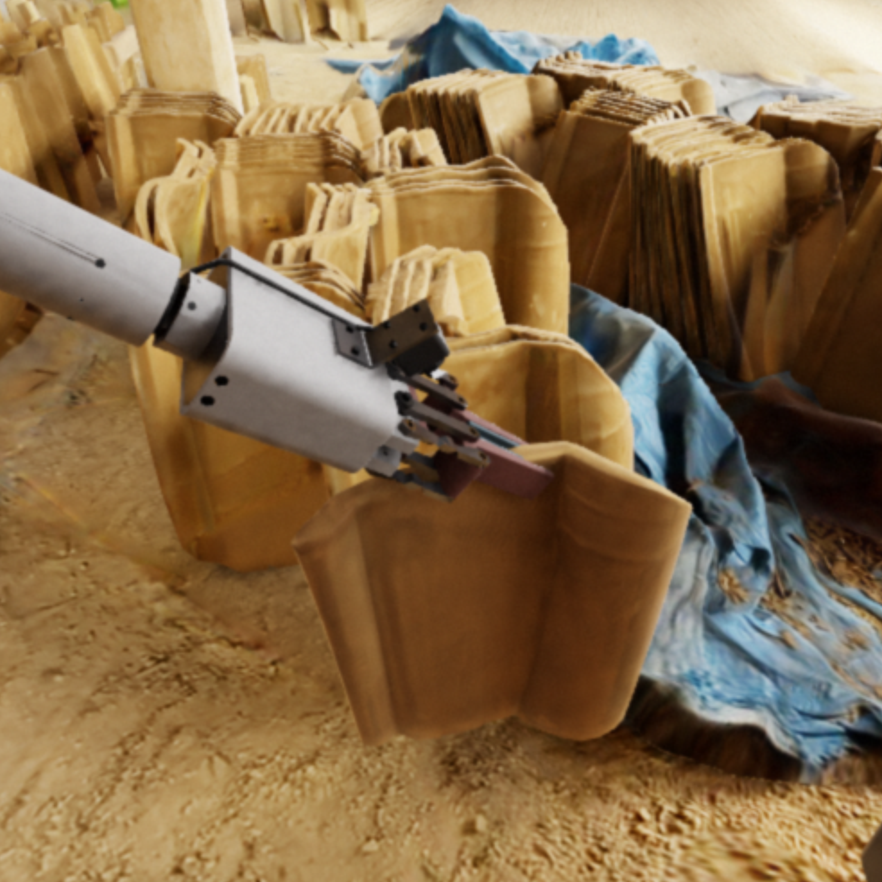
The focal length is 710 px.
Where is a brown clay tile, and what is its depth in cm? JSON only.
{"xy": [590, 560], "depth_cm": 44.3}
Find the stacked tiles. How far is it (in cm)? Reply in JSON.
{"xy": [710, 323], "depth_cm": 97.3}
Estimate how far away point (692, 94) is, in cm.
130.7
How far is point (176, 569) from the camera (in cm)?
77.6
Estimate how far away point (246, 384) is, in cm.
27.6
